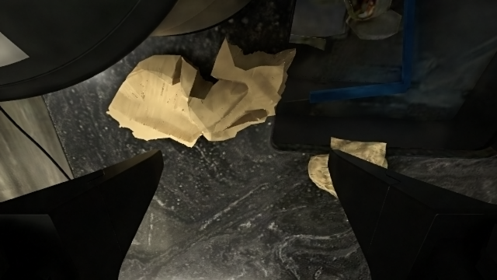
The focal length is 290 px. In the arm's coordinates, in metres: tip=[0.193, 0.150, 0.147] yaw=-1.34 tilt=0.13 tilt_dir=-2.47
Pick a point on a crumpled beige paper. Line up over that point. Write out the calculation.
Crumpled beige paper: pixel (141, 109)
Going straight down, the gripper lands at: (242, 106)
Error right in the image ≈ -0.077 m
Error up in the image ≈ -0.020 m
Image right, in the arm's axes = (cos(yaw), sin(yaw)) = (cos(-1.34), sin(-1.34)) = (0.229, -0.973)
Image up, in the arm's axes = (-sin(yaw), cos(yaw)) = (0.973, 0.229)
Move = error right × image right + error up × image up = -0.077 × (0.229, -0.973) + (-0.020) × (0.973, 0.229) = (-0.037, 0.070) m
New position = tip + move = (0.193, 0.150) + (-0.037, 0.070) = (0.156, 0.220) m
Length of the move = √((-0.037)² + 0.070²) = 0.079 m
Already lined up (within 0.02 m)? 0.079 ≥ 0.02, so no
